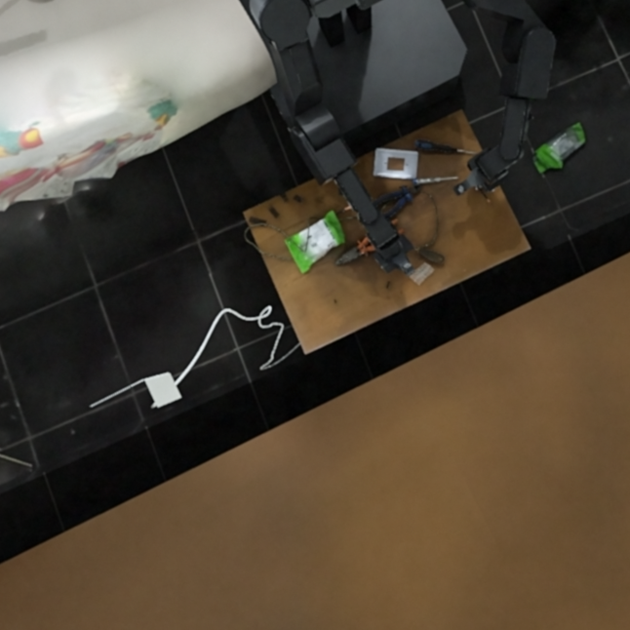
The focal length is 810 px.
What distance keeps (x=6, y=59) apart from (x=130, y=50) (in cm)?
35.2

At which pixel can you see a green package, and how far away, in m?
(547, 151), 2.675 m

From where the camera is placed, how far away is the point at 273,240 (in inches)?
90.92

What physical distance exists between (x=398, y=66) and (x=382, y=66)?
0.159 feet

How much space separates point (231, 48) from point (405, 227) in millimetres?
684

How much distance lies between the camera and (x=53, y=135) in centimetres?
220.5

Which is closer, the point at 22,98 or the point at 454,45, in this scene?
the point at 22,98

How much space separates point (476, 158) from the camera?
2.067m

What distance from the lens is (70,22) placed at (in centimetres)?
221.3

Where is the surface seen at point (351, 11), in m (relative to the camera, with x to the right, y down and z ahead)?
(0.110, -0.908, 2.380)

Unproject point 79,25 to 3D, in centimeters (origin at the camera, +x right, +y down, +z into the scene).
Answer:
(-65.5, -80.3, 221.3)

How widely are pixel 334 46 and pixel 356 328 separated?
903 mm

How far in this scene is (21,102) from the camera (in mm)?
2208

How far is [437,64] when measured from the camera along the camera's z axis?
247.9 cm

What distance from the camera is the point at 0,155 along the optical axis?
2210 mm

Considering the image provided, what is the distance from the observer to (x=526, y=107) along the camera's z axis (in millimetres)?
1966

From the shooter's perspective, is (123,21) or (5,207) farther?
(5,207)
